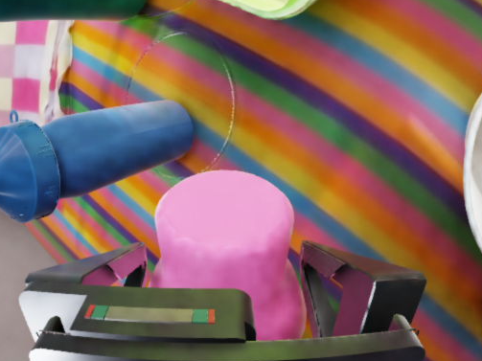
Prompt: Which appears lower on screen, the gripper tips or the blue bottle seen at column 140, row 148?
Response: In the image, the gripper tips appear lower than the blue bottle seen at column 140, row 148.

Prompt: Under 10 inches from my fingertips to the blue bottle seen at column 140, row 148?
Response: yes

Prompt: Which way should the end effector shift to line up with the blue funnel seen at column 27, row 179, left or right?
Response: I'd say left.

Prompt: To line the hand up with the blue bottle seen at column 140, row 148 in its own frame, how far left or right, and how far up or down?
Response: Shift 7.8 centimeters left and 2.2 centimeters up.

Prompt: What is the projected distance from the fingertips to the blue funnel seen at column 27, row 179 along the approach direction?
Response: Still 5.8 centimeters.

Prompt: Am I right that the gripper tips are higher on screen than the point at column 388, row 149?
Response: No.

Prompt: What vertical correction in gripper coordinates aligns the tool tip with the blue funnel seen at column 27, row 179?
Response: Move 2.6 centimeters up.

